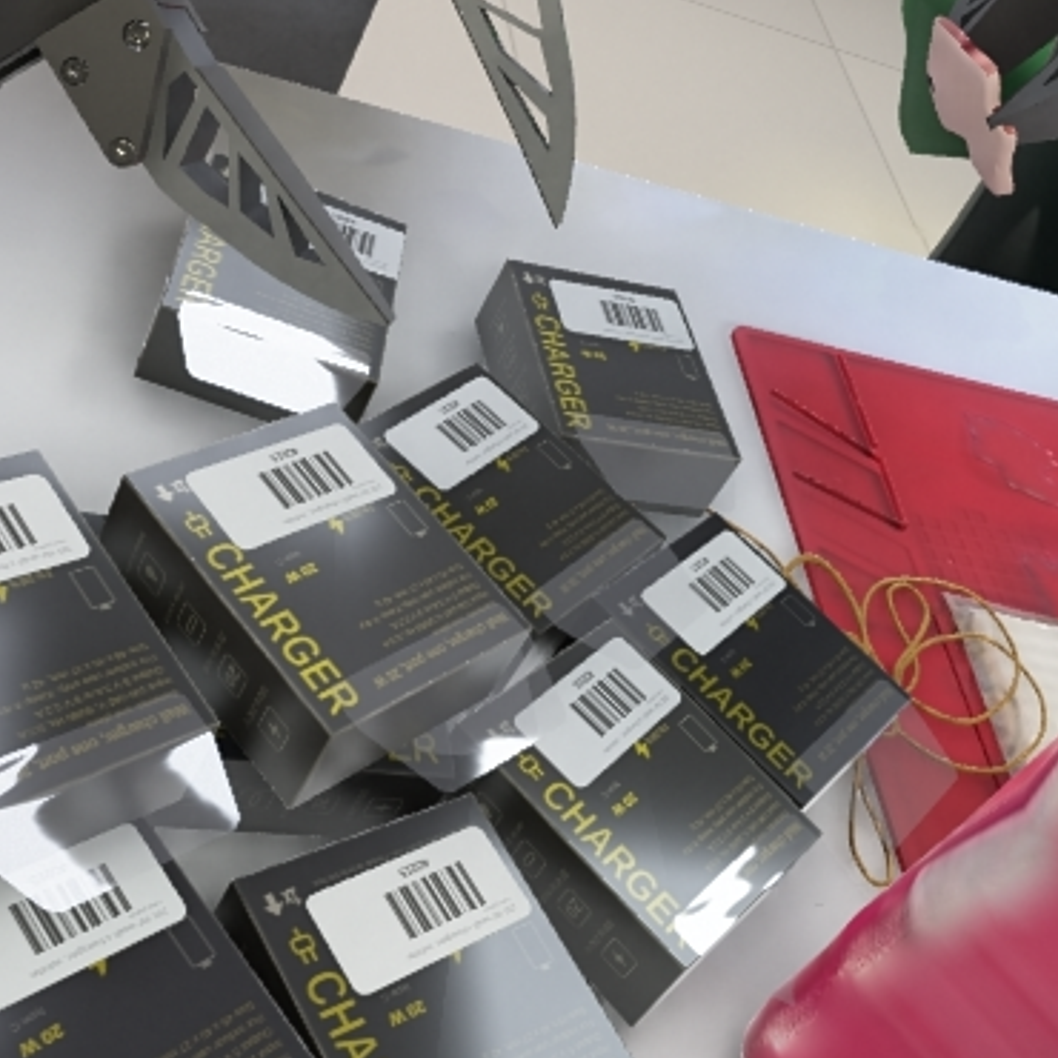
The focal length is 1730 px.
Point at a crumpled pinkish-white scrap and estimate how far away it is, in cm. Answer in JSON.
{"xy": [953, 55], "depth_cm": 48.5}
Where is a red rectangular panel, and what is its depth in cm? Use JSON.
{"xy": [879, 490], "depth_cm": 69.3}
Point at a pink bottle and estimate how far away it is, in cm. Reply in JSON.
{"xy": [950, 1013], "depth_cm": 41.4}
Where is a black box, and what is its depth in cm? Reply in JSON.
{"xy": [327, 596], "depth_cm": 44.4}
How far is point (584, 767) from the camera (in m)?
0.48
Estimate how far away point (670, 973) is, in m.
0.45
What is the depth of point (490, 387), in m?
0.58
